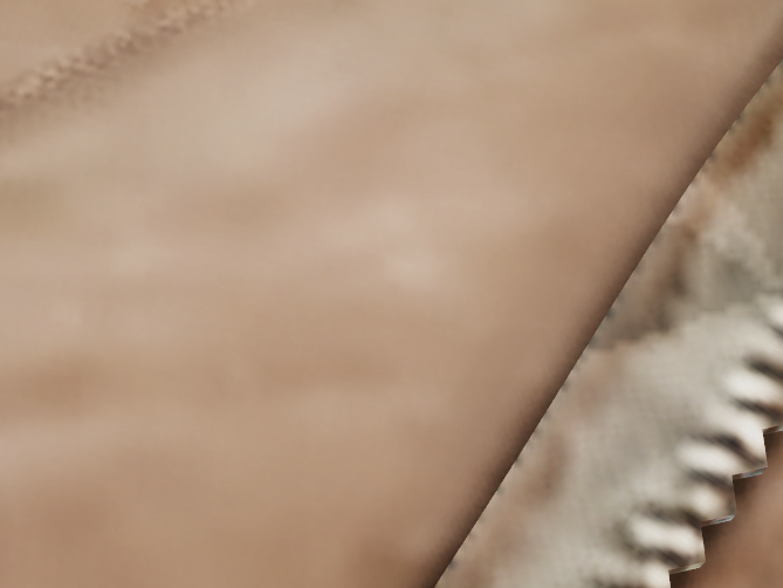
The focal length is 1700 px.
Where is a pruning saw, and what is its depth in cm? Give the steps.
Pixel: (623, 508)
Edges: (537, 427), (702, 537)
Apparent size = √((702 - 537)² + (537 - 427)²) = 198 px
Actual size ≈ 1.7 cm
Distance = focal length · actual size / apparent size = 1700 · 1.7 / 198 = 14.6 cm
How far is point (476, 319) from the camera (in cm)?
16.0
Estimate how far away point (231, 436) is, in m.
0.15
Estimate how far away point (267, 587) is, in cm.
14.7
